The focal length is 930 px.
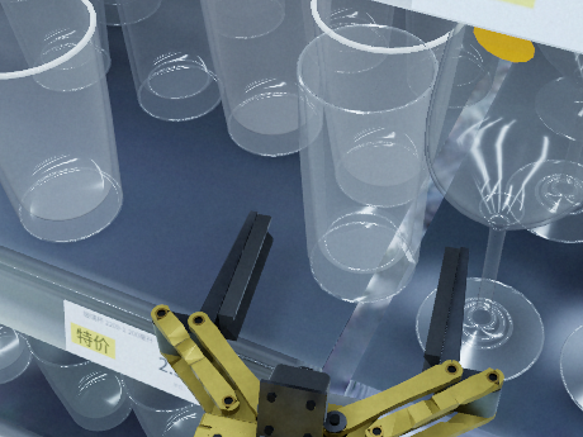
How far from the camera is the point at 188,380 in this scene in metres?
0.45

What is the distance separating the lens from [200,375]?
1.376 feet

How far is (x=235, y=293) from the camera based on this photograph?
0.46 meters

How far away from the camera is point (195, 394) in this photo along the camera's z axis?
0.45 metres

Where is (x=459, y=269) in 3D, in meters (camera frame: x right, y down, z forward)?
(0.083, 0.025, 0.461)

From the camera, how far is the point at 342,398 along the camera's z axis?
41.4 centimetres

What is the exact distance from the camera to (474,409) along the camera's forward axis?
0.43m

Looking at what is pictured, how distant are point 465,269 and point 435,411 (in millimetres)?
86

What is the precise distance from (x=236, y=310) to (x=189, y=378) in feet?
0.13

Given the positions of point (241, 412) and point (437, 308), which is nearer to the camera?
point (241, 412)

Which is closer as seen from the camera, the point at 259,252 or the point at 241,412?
the point at 241,412

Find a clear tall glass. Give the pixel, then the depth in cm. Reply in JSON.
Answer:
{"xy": [388, 95], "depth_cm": 47.2}

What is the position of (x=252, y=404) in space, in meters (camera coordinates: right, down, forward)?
(-0.017, 0.081, 0.408)

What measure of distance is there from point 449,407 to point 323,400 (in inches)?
2.65

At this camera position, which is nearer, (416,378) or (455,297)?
(416,378)

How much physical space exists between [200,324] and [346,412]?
8.2 cm

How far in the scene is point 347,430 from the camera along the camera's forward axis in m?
0.40

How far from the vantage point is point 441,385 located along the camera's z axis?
412mm
